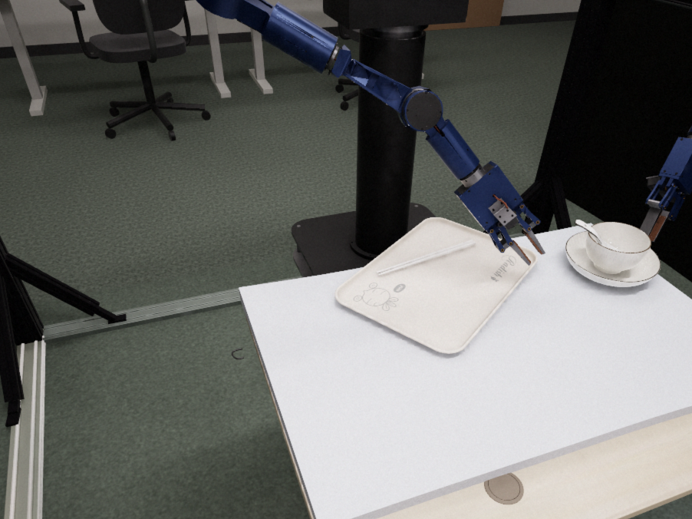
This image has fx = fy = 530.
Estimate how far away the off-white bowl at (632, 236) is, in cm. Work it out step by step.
Real span ≈ 10.6 cm
Edge pixels: (618, 222), (618, 273)
Apparent span = 273 − 222 = 51 px
Depth = focal length × real span ÷ apparent span = 530 × 10.6 ÷ 51 = 110.2 cm
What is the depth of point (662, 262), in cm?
231.3
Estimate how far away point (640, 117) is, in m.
2.246
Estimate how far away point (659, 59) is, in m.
2.110
